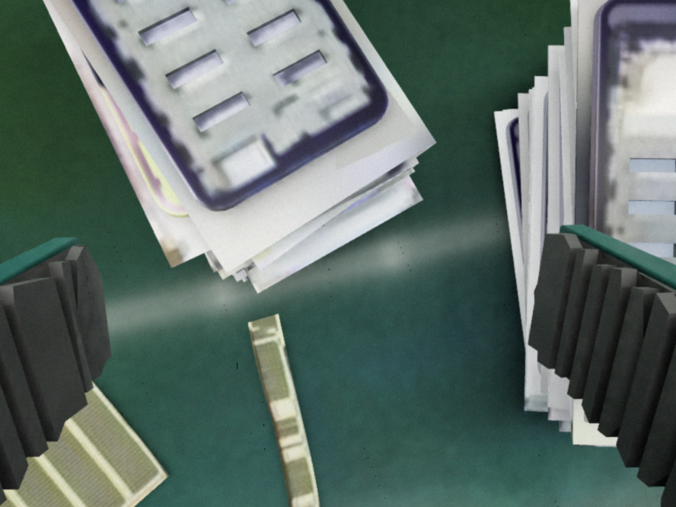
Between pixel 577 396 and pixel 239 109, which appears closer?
pixel 577 396

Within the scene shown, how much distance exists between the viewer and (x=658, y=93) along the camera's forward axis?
171mm

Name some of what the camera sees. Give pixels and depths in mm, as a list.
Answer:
- thin rectangular sheet (585,113): 175 mm
- narrow yellow sticker strip (299,467): 246 mm
- grey rectangular panel (230,43): 142 mm

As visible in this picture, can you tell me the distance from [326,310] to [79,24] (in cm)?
17.9

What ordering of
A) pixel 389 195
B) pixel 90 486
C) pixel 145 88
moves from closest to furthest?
pixel 145 88 → pixel 389 195 → pixel 90 486

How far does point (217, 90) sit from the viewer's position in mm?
140

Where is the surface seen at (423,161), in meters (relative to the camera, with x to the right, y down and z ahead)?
(0.053, -0.057, 0.265)

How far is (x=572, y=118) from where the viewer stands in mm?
189

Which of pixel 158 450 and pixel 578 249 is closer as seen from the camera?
pixel 578 249

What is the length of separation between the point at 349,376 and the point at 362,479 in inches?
2.36

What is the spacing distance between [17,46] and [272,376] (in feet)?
0.838

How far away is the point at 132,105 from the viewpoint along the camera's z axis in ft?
0.456

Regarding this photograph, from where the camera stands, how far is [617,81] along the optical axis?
0.171m

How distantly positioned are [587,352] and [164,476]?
25.0cm

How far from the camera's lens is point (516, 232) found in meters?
0.259

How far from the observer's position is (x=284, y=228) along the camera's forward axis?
0.143 metres

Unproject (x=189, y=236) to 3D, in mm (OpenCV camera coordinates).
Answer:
(-51, -6, 143)

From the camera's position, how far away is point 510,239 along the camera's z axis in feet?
0.869
